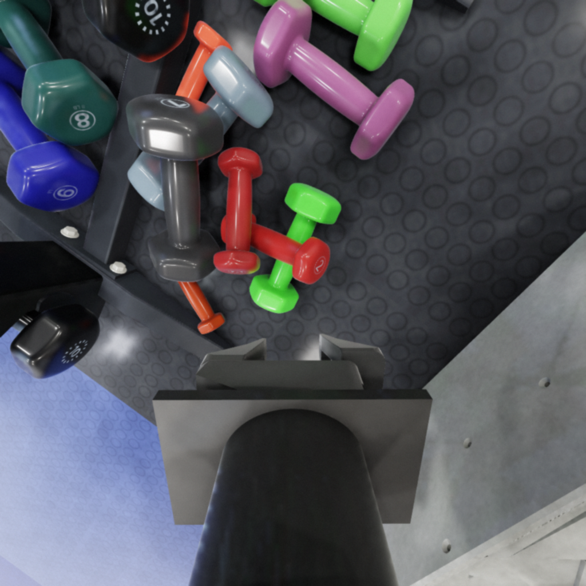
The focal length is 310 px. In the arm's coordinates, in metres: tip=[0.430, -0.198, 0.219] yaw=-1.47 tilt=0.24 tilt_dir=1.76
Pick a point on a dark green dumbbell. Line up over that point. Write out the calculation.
Dark green dumbbell: pixel (54, 101)
Where the gripper would land: (330, 266)
Error right in the image: about -0.271 m
Error up in the image: about 0.184 m
Image right, in the arm's axes = (cos(yaw), sin(yaw)) = (cos(-1.47), sin(-1.47)) = (0.101, -0.995)
Image up, in the arm's axes = (-sin(yaw), cos(yaw)) = (0.995, 0.101)
Move = error right * image right + error up * image up = -0.271 * (0.101, -0.995) + 0.184 * (0.995, 0.101) = (0.156, 0.288) m
Goal = tip + move = (0.430, -0.198) + (0.156, 0.288) = (0.586, 0.090) m
Length of the move = sqrt(0.156^2 + 0.288^2) = 0.328 m
Lined up before the move (within 0.02 m)? 0.328 >= 0.02, so no
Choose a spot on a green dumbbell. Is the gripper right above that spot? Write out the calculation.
Green dumbbell: pixel (320, 204)
Where the gripper would land: (330, 266)
Error right in the image: about -0.006 m
Error up in the image: about 0.085 m
Image right, in the arm's axes = (cos(yaw), sin(yaw)) = (cos(-1.47), sin(-1.47)) = (0.101, -0.995)
Image up, in the arm's axes = (-sin(yaw), cos(yaw)) = (0.995, 0.101)
Move = error right * image right + error up * image up = -0.006 * (0.101, -0.995) + 0.085 * (0.995, 0.101) = (0.084, 0.015) m
Goal = tip + move = (0.430, -0.198) + (0.084, 0.015) = (0.514, -0.183) m
Length of the move = sqrt(0.084^2 + 0.015^2) = 0.085 m
Lined up (within 0.02 m)? 0.085 >= 0.02, so no
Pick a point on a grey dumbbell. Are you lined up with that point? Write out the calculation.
Grey dumbbell: pixel (196, 136)
Where the gripper would land: (330, 266)
Error right in the image: about -0.111 m
Error up in the image: about 0.147 m
Image right, in the arm's axes = (cos(yaw), sin(yaw)) = (cos(-1.47), sin(-1.47)) = (0.101, -0.995)
Image up, in the arm's axes = (-sin(yaw), cos(yaw)) = (0.995, 0.101)
Move = error right * image right + error up * image up = -0.111 * (0.101, -0.995) + 0.147 * (0.995, 0.101) = (0.135, 0.125) m
Goal = tip + move = (0.430, -0.198) + (0.135, 0.125) = (0.565, -0.073) m
Length of the move = sqrt(0.135^2 + 0.125^2) = 0.184 m
Lined up (within 0.02 m)? 0.184 >= 0.02, so no
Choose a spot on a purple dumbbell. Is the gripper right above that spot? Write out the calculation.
Purple dumbbell: pixel (355, 100)
Where the gripper would land: (330, 266)
Error right in the image: about 0.023 m
Error up in the image: about 0.184 m
Image right, in the arm's axes = (cos(yaw), sin(yaw)) = (cos(-1.47), sin(-1.47)) = (0.101, -0.995)
Image up, in the arm's axes = (-sin(yaw), cos(yaw)) = (0.995, 0.101)
Move = error right * image right + error up * image up = 0.023 * (0.101, -0.995) + 0.184 * (0.995, 0.101) = (0.185, -0.004) m
Goal = tip + move = (0.430, -0.198) + (0.185, -0.004) = (0.615, -0.202) m
Length of the move = sqrt(0.185^2 + (-0.004)^2) = 0.185 m
Lined up (within 0.02 m)? 0.185 >= 0.02, so no
